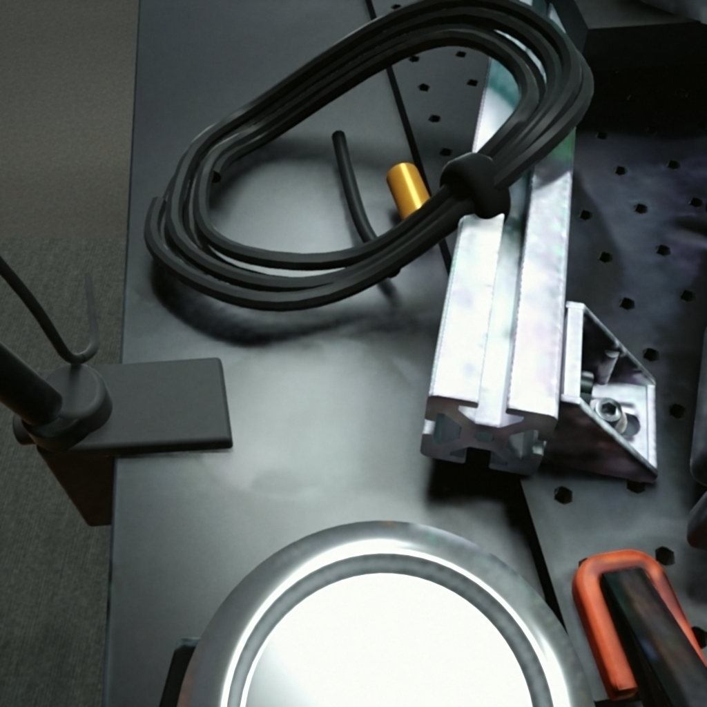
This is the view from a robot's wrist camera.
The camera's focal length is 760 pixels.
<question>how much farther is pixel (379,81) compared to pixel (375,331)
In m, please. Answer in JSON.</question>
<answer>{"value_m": 0.100}</answer>
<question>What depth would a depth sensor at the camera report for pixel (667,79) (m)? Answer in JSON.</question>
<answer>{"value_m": 0.391}</answer>
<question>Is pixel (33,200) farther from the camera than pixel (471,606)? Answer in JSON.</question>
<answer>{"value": true}</answer>
